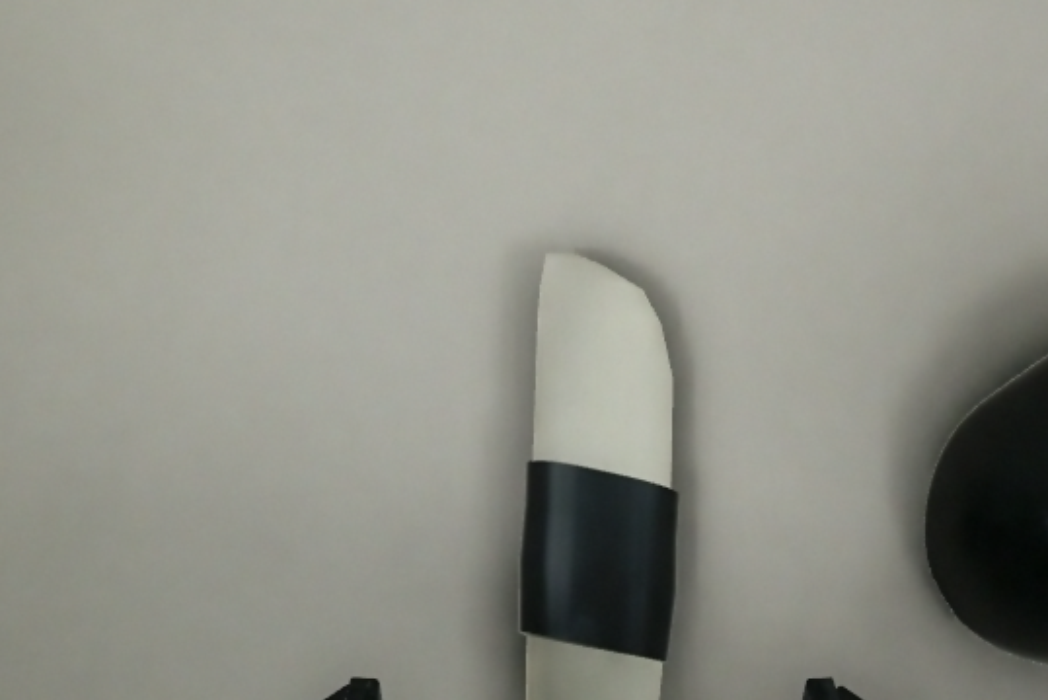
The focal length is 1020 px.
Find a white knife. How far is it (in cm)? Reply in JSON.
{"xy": [600, 578], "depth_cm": 14.0}
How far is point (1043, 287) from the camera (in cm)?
16.4
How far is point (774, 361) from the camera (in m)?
0.161
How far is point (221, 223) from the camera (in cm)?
16.7
